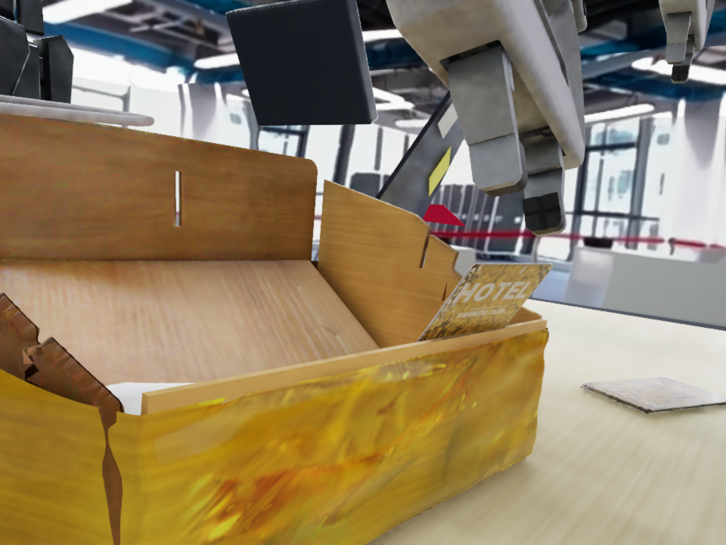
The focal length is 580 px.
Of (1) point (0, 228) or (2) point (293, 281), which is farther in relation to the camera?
(2) point (293, 281)

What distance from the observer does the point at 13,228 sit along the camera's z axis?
234mm

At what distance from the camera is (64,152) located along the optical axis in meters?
0.245

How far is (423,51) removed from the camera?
20.9cm

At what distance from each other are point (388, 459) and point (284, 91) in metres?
1.968

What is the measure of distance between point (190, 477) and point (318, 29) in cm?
186.3

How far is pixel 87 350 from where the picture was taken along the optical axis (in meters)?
0.220

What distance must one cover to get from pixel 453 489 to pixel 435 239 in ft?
0.425

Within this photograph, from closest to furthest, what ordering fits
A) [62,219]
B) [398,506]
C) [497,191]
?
[398,506]
[497,191]
[62,219]

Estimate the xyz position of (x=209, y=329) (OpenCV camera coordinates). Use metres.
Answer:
(-0.070, 0.026, 0.265)

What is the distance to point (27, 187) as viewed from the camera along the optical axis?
23.6 cm

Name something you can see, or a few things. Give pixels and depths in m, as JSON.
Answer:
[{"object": "white cable", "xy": [13, 108], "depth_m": 0.186}, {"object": "room key card", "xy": [490, 300], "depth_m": 0.213}]

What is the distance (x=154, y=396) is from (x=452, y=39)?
6.04 inches

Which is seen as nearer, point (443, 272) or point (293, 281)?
point (443, 272)

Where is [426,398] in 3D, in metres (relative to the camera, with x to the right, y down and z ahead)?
(0.022, 0.044, 0.202)

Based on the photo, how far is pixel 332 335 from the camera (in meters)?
0.313

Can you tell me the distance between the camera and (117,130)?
26.1 cm

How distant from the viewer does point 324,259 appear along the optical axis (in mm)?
367
